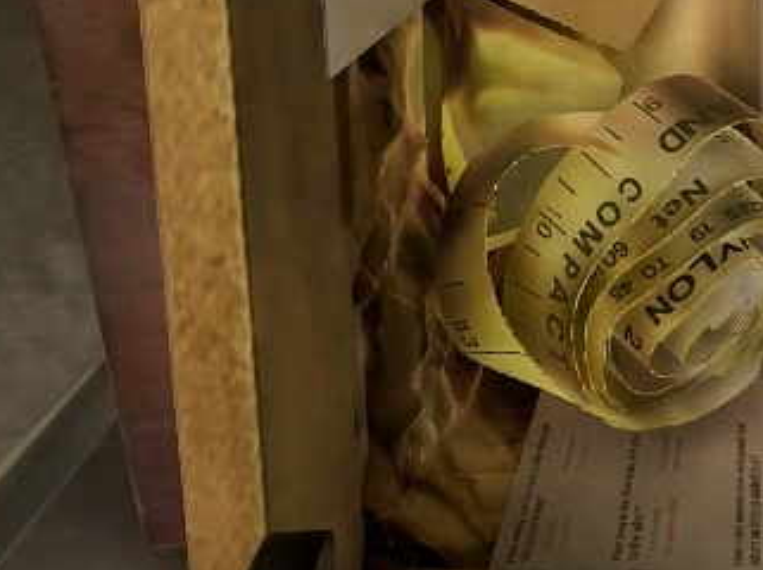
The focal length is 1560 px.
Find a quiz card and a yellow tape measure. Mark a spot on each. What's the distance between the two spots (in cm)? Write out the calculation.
Quiz card: at (600, 561), depth ≈ 24.4 cm
Yellow tape measure: at (623, 276), depth ≈ 26.0 cm
Gap across the image ≈ 4.3 cm
Depth gap = 26.0 - 24.4 = 1.6 cm
Total distance = √(gap across the image² + depth gap²) = √(4.3² + 1.6²) = 4.6 cm
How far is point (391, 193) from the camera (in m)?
0.262
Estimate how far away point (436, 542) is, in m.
0.259
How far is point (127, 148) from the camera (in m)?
0.315
